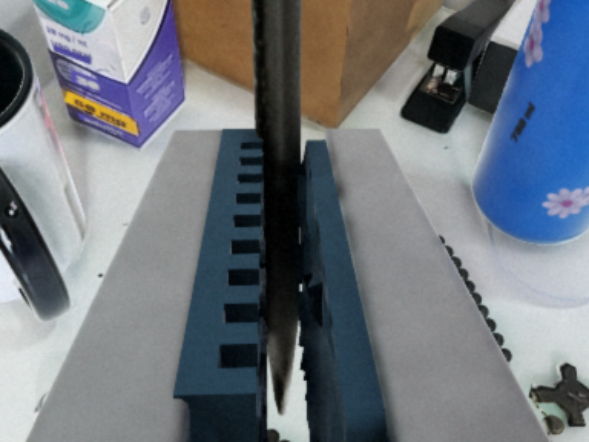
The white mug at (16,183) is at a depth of 0.27m.
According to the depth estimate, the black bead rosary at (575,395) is 0.30m from the camera.
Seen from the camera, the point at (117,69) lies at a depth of 0.34m.
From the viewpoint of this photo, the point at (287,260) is 0.07m away.
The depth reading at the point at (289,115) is 0.06m.
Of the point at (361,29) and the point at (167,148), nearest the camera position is the point at (167,148).
